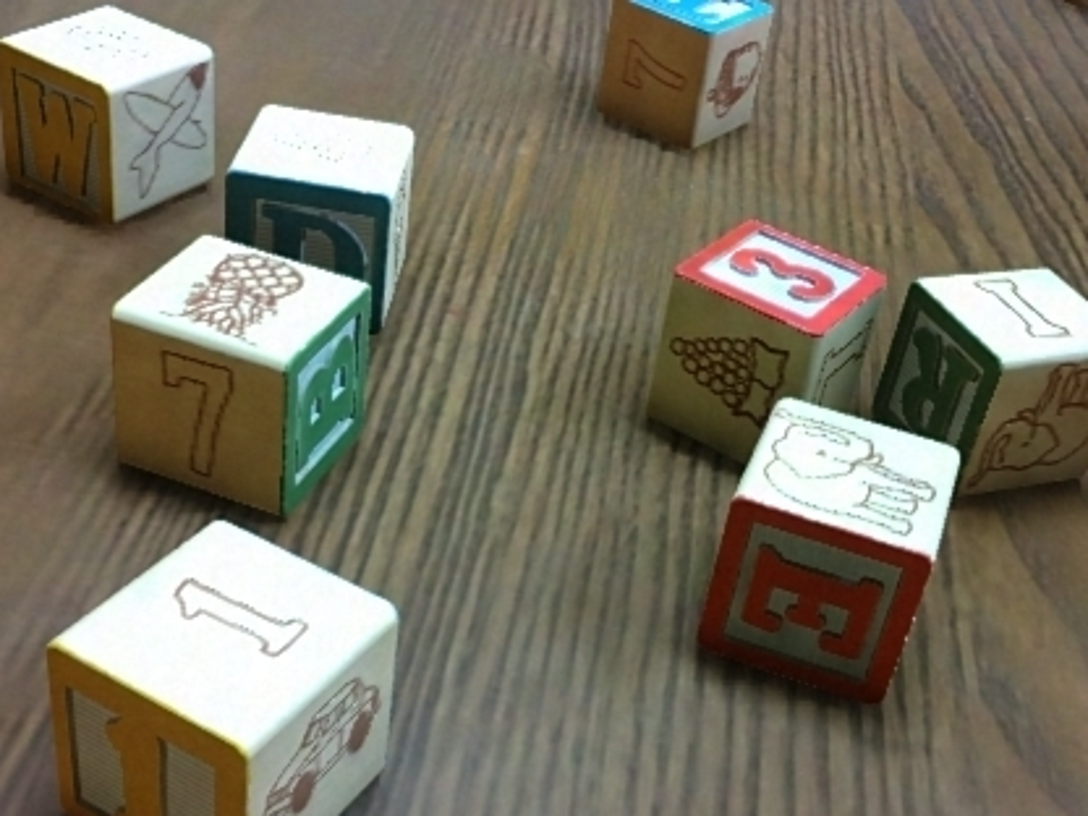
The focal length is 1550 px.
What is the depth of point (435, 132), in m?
0.37
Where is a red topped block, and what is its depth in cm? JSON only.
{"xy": [759, 283], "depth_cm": 27.1}
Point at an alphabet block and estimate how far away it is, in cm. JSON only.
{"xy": [861, 513], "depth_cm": 22.1}
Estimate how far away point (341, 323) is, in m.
0.24
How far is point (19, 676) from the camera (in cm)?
21.5
